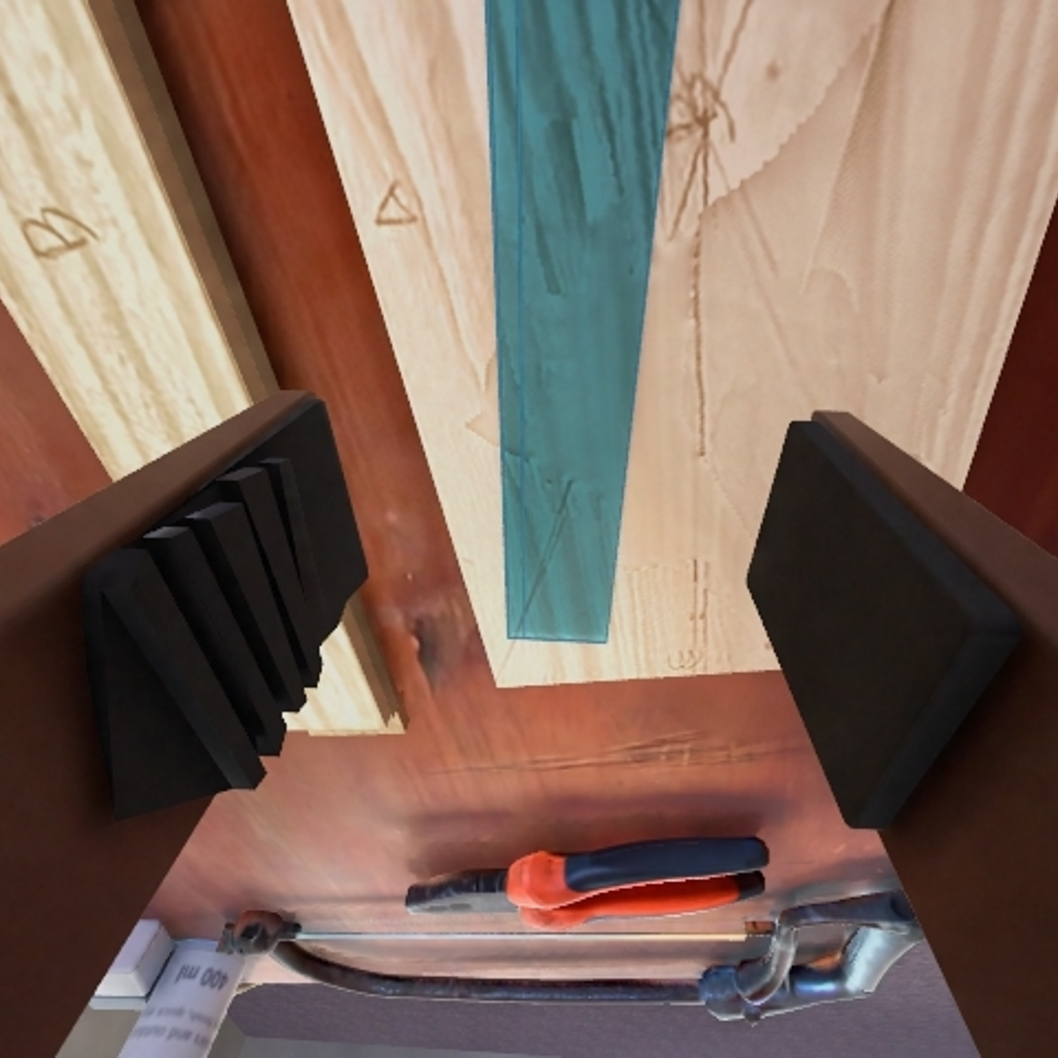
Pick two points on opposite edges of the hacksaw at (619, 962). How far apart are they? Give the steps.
Actual span ≈ 41.0 cm
Endpoints: (300, 974), (908, 953)
Span in the image = √((908 − 300)² + (974 − 953)²) = 608 px
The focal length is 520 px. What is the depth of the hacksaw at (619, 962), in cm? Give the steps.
Depth = focal length × actual span / span in the image = 520 × 41.0 / 608 = 35.1 cm
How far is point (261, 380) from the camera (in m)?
0.132
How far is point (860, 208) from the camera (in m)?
0.104
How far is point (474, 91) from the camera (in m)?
0.096
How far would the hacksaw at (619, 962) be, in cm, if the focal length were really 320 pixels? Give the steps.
Depth = focal length × actual span / span in the image = 320 × 41.0 / 608 = 21.6 cm
